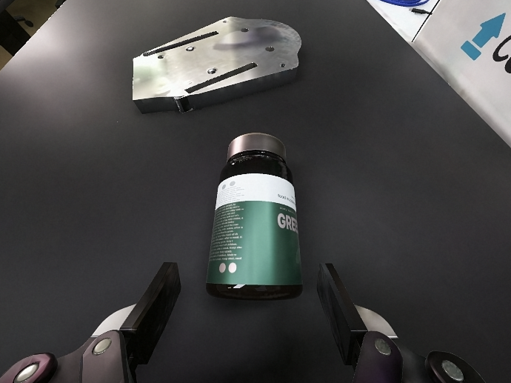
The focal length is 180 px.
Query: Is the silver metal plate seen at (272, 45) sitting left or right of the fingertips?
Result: Aligning the TCP with the silver metal plate seen at (272, 45) requires a shift to the right.
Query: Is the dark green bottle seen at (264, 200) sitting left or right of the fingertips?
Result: Aligning the TCP with the dark green bottle seen at (264, 200) requires a shift to the right.
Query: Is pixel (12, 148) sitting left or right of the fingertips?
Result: Aligning the TCP with pixel (12, 148) requires a shift to the left.
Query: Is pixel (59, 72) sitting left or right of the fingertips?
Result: Aligning the TCP with pixel (59, 72) requires a shift to the left.
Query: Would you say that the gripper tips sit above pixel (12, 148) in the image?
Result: No.
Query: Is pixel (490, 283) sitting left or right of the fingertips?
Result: Aligning the TCP with pixel (490, 283) requires a shift to the right.
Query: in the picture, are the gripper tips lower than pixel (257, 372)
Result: No.
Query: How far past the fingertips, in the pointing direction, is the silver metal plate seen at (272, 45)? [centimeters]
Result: In the gripper's forward direction, the gap from the tips to the silver metal plate seen at (272, 45) measures 23.6cm.
